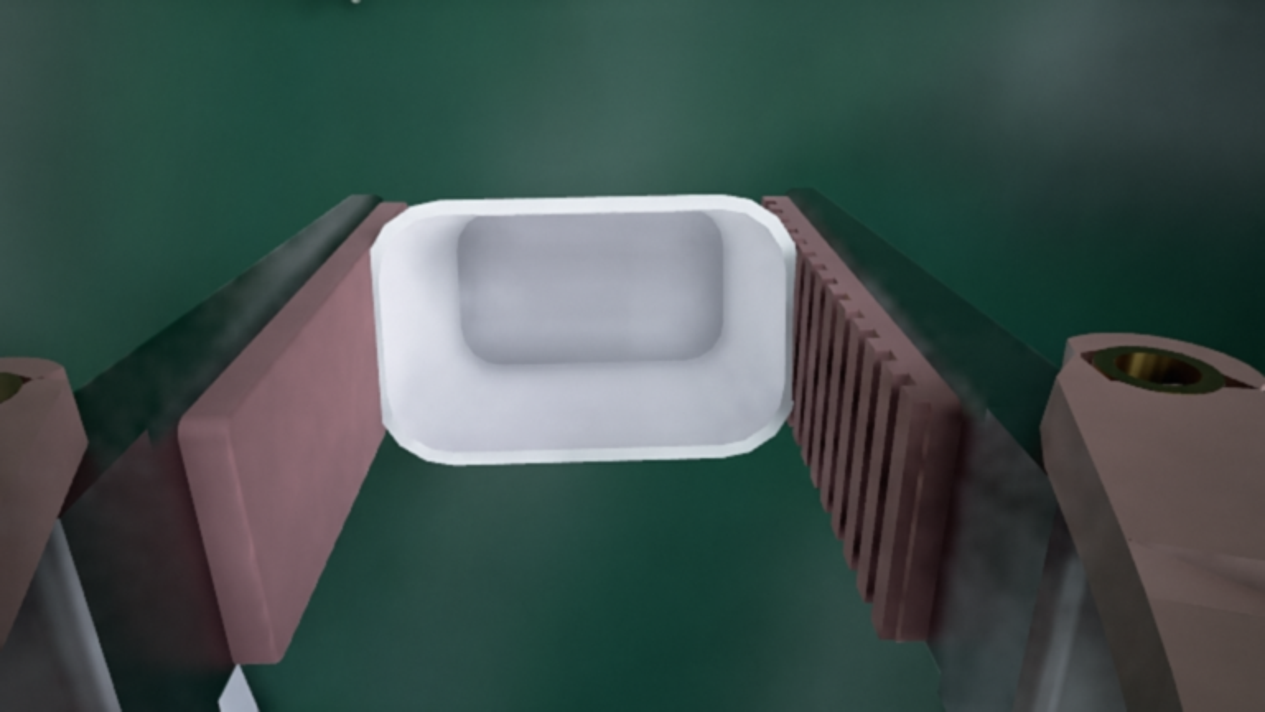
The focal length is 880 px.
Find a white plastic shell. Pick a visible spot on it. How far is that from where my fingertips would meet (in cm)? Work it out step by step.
Where the fingertips would meet: pixel (588, 272), depth ≈ 11.0 cm
White plastic shell: pixel (460, 383), depth ≈ 11.7 cm
Ahead = object depth - fingertip depth = 11.7 - 11.0 = 0.7 cm
Right of the fingertips ≈ -1.7 cm
Down from the fingertips ≈ 1.4 cm
Distance = √(ahead² + right² + down²) = √(0.7² + (-1.7)² + 1.4²) = 2.3 cm
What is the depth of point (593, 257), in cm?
13.2
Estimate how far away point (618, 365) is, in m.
0.13
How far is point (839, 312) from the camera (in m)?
0.07
